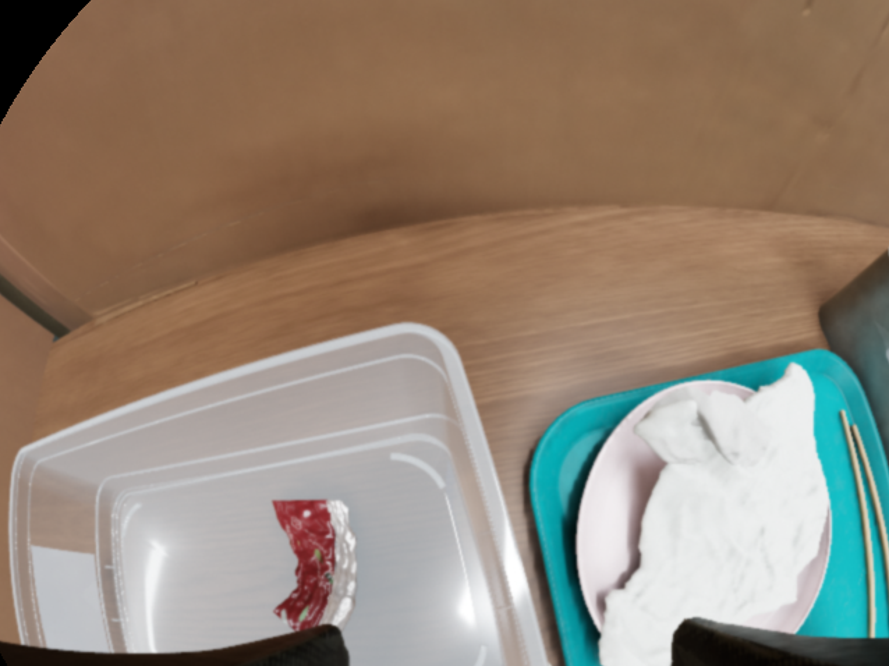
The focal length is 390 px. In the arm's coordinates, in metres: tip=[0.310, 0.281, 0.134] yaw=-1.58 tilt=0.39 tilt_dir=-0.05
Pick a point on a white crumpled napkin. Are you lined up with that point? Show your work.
White crumpled napkin: at (729, 484)
Spot straight below the gripper: (495, 593)
Error right in the picture ≈ 0.118 m
Error up in the picture ≈ 0.044 m
Picture right, in the arm's axes = (cos(yaw), sin(yaw)) = (cos(-1.58), sin(-1.58)) = (-0.009, -1.000)
Picture up, in the arm's axes = (-sin(yaw), cos(yaw)) = (1.000, -0.009)
Move = error right · picture right + error up · picture up = 0.118 · (-0.009, -1.000) + 0.044 · (1.000, -0.009) = (0.043, -0.118) m
Goal = tip + move = (0.310, 0.281) + (0.043, -0.118) = (0.353, 0.163) m
Distance to move = √(0.043² + (-0.118)²) = 0.126 m
Lined up (within 0.02 m)? 0.126 ≥ 0.02, so no
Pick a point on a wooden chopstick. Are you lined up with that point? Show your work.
Wooden chopstick: at (861, 453)
Spot straight below the gripper: (495, 593)
Error right in the picture ≈ 0.305 m
Error up in the picture ≈ 0.058 m
Picture right, in the arm's axes = (cos(yaw), sin(yaw)) = (cos(-1.58), sin(-1.58)) = (-0.009, -1.000)
Picture up, in the arm's axes = (-sin(yaw), cos(yaw)) = (1.000, -0.009)
Move = error right · picture right + error up · picture up = 0.305 · (-0.009, -1.000) + 0.058 · (1.000, -0.009) = (0.055, -0.306) m
Goal = tip + move = (0.310, 0.281) + (0.055, -0.306) = (0.365, -0.025) m
Distance to move = √(0.055² + (-0.306)²) = 0.311 m
Lined up (within 0.02 m)? 0.311 ≥ 0.02, so no
